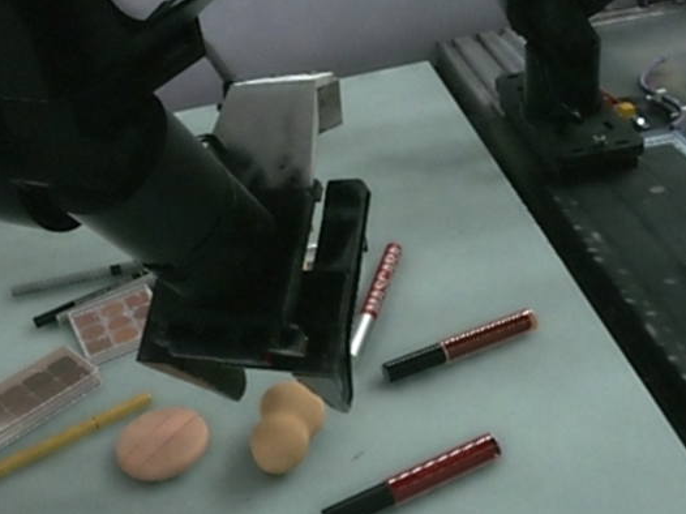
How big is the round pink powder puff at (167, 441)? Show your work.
Real span ≈ 5.7 cm
Edge pixels: (117, 461), (205, 426)
Span in pixels = √((205 - 117)² + (461 - 426)²) = 95 px
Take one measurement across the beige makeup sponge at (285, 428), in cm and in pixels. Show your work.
Real span ≈ 3.5 cm
Edge pixels: (259, 413), (308, 442)
Span in pixels = √((308 - 259)² + (442 - 413)²) = 57 px
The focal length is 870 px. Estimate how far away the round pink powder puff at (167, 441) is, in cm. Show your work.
Depth = focal length × real span / span in pixels = 870 × 5.7 / 95 = 52.2 cm
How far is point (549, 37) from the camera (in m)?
0.69
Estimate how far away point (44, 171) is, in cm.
33.7
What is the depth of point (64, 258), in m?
0.77
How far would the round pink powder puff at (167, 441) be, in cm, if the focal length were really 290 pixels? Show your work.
Depth = focal length × real span / span in pixels = 290 × 5.7 / 95 = 17.4 cm
